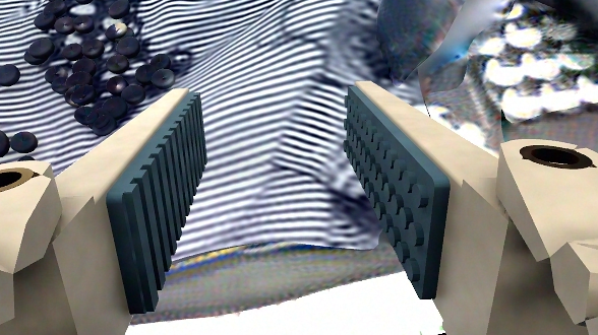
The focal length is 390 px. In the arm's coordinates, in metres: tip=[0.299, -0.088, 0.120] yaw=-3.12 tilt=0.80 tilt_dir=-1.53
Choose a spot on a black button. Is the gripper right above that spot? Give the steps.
Black button: at (8, 70)
Spot straight below the gripper: (281, 224)
Gap right in the picture ≈ -0.173 m
Gap up in the picture ≈ 0.110 m
Picture right, in the arm's axes = (cos(yaw), sin(yaw)) = (cos(-3.12), sin(-3.12)) = (-1.000, -0.022)
Picture up, in the arm's axes = (-sin(yaw), cos(yaw)) = (0.022, -1.000)
Move = gap right × picture right + gap up × picture up = -0.173 × (-1.000, -0.022) + 0.110 × (0.022, -1.000) = (0.175, -0.106) m
New position = tip + move = (0.299, -0.088) + (0.175, -0.106) = (0.474, -0.194) m
Length of the move = √(0.175² + (-0.106)²) = 0.205 m
Lined up (within 0.02 m)? 0.205 ≥ 0.02, so no
